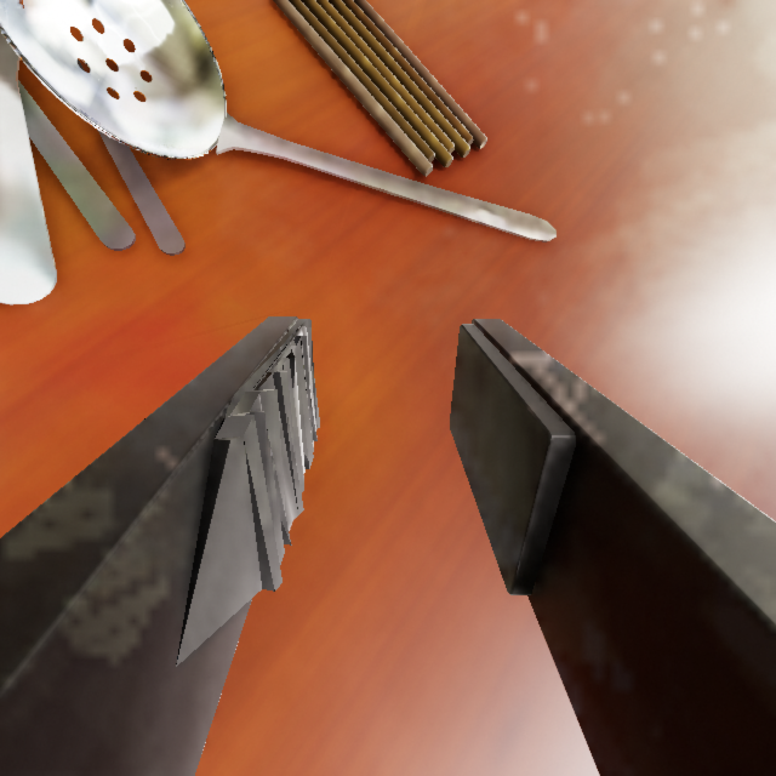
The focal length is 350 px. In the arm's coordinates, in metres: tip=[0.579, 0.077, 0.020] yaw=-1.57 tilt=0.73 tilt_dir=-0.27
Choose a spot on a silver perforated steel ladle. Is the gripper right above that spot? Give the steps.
Silver perforated steel ladle: at (173, 103)
Spot straight below the gripper: (347, 416)
Offset right in the image: about -0.075 m
Offset up in the image: about 0.127 m
Image right, in the arm's axes = (cos(yaw), sin(yaw)) = (cos(-1.57), sin(-1.57)) = (0.001, -1.000)
Image up, in the arm's axes = (-sin(yaw), cos(yaw)) = (1.000, 0.001)
Move = offset right * image right + offset up * image up = -0.075 * (0.001, -1.000) + 0.127 * (1.000, 0.001) = (0.127, 0.075) m
New position = tip + move = (0.579, 0.077) + (0.127, 0.075) = (0.706, 0.152) m
Length of the move = sqrt(0.127^2 + 0.075^2) = 0.147 m
Lined up (within 0.02 m)? 0.147 >= 0.02, so no
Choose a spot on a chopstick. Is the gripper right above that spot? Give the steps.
Chopstick: at (336, 30)
Spot straight below the gripper: (347, 416)
Offset right in the image: about -0.011 m
Offset up in the image: about 0.193 m
Image right, in the arm's axes = (cos(yaw), sin(yaw)) = (cos(-1.57), sin(-1.57)) = (0.001, -1.000)
Image up, in the arm's axes = (-sin(yaw), cos(yaw)) = (1.000, 0.001)
Move = offset right * image right + offset up * image up = -0.011 * (0.001, -1.000) + 0.193 * (1.000, 0.001) = (0.193, 0.011) m
New position = tip + move = (0.579, 0.077) + (0.193, 0.011) = (0.772, 0.088) m
Length of the move = sqrt(0.193^2 + 0.011^2) = 0.193 m
Lined up (within 0.02 m)? 0.193 >= 0.02, so no
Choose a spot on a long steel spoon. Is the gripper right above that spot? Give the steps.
Long steel spoon: at (171, 238)
Spot straight below the gripper: (347, 416)
Offset right in the image: about -0.069 m
Offset up in the image: about 0.065 m
Image right, in the arm's axes = (cos(yaw), sin(yaw)) = (cos(-1.57), sin(-1.57)) = (0.001, -1.000)
Image up, in the arm's axes = (-sin(yaw), cos(yaw)) = (1.000, 0.001)
Move = offset right * image right + offset up * image up = -0.069 * (0.001, -1.000) + 0.065 * (1.000, 0.001) = (0.065, 0.069) m
New position = tip + move = (0.579, 0.077) + (0.065, 0.069) = (0.644, 0.146) m
Length of the move = sqrt(0.065^2 + 0.069^2) = 0.095 m
Lined up (within 0.02 m)? 0.095 >= 0.02, so no
